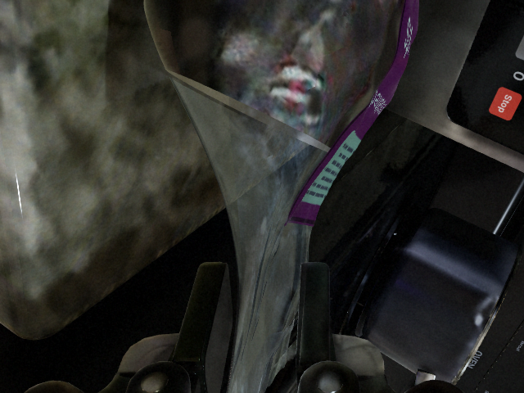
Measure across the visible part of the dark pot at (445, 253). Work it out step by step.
True size ≈ 14.0 cm
Edge pixels: (404, 367), (475, 225)
Size in pixels = √((475 − 404)² + (367 − 225)²) = 159 px
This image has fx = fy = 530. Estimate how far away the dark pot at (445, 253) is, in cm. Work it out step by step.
Depth = focal length × true size ÷ size in pixels = 530 × 14.0 ÷ 159 = 46.7 cm
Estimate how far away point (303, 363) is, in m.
0.111
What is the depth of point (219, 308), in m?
0.130
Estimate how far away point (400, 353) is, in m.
0.456
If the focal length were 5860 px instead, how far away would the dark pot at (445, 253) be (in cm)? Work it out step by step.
Depth = focal length × true size ÷ size in pixels = 5860 × 14.0 ÷ 159 = 516.0 cm
